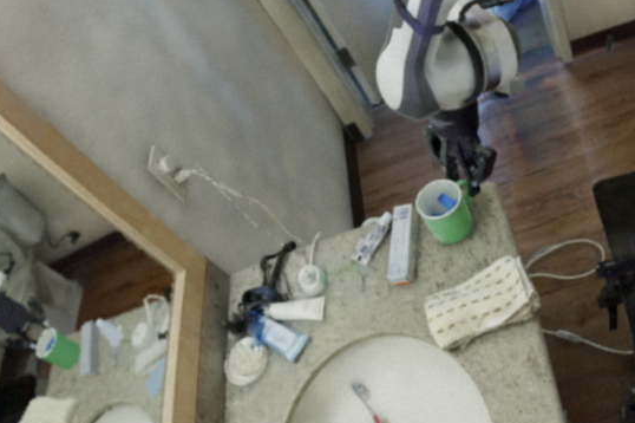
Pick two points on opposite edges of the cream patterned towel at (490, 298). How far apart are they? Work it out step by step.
Actual span ≈ 16.1 cm
Edges: (429, 327), (531, 280)
Span in the image = √((531 - 429)² + (327 - 280)²) = 112 px
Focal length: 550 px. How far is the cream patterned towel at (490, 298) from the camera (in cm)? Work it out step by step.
Depth = focal length · actual span / span in the image = 550 · 16.1 / 112 = 79.1 cm
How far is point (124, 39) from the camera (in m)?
1.020
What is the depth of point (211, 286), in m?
1.030
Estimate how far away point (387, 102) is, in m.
0.621
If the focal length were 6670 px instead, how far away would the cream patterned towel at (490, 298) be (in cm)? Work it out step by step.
Depth = focal length · actual span / span in the image = 6670 · 16.1 / 112 = 958.8 cm
